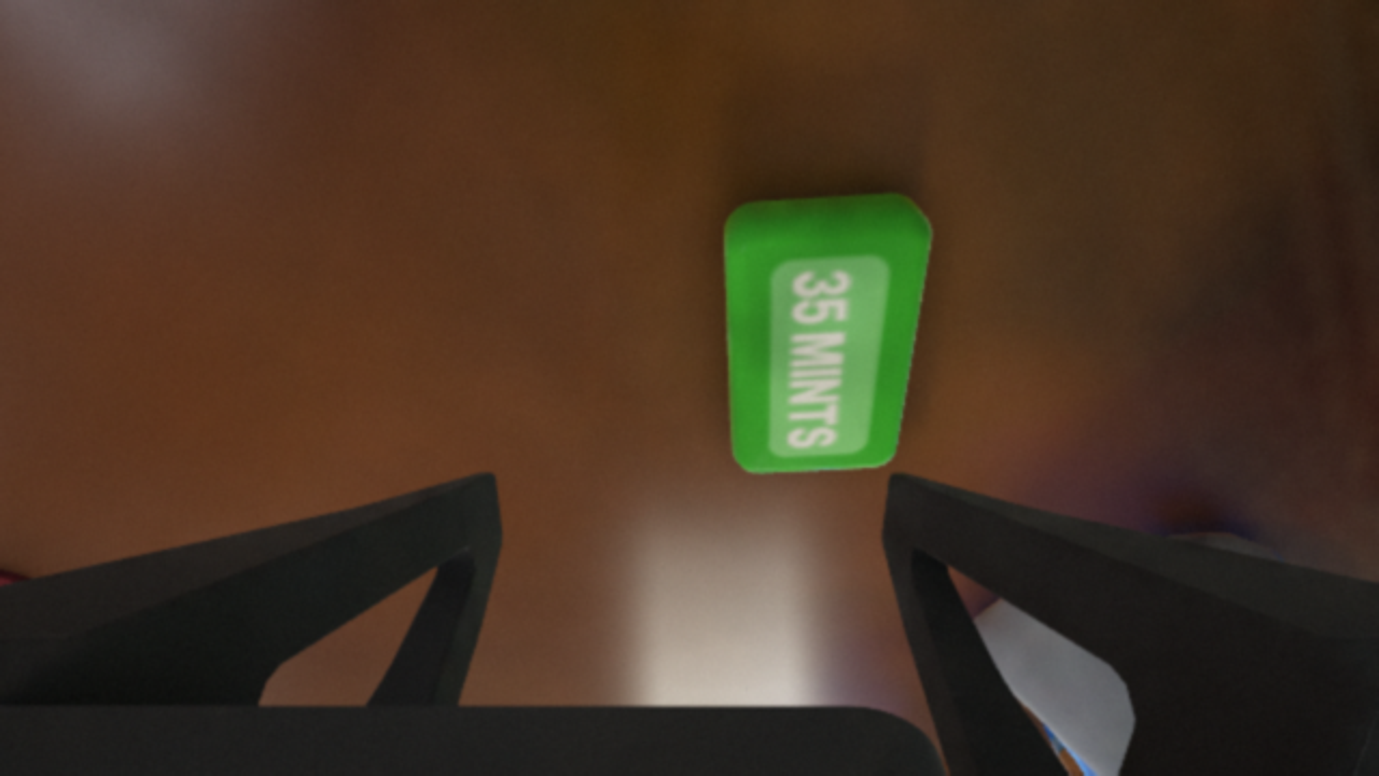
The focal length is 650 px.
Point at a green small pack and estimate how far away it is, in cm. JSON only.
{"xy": [854, 292], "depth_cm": 15.8}
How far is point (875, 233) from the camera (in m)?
0.149
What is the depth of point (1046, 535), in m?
0.067
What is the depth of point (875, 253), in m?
0.152
